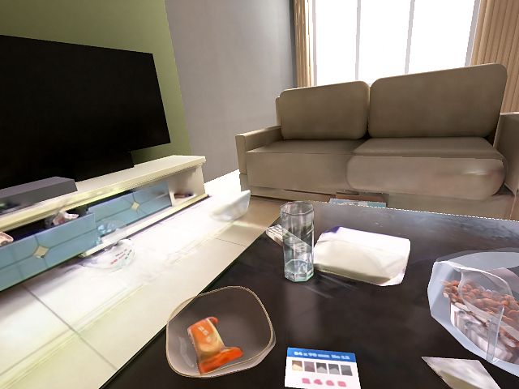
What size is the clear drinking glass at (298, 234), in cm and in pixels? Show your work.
Physical size ≈ 15.9 cm
Opposite edges: (296, 200), (301, 281)
Apparent size = √((301 − 296)² + (281 − 200)²) = 81 px
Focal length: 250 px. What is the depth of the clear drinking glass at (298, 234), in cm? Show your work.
Depth = focal length × physical size ÷ apparent size = 250 × 15.9 ÷ 81 = 49.1 cm
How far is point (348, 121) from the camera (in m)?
2.03
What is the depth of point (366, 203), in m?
1.40
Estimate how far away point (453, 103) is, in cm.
164.7
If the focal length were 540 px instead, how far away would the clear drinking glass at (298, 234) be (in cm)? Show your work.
Depth = focal length × physical size ÷ apparent size = 540 × 15.9 ÷ 81 = 106.0 cm
